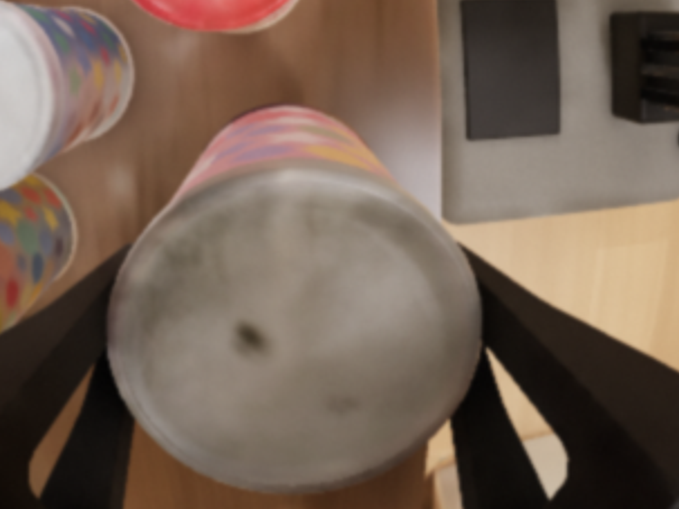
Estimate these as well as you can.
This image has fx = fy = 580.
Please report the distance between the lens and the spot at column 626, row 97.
29.8 inches

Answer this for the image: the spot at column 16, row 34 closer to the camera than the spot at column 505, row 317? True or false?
False

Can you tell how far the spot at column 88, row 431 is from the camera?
3.8 inches

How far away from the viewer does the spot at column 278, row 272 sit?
3.5 inches

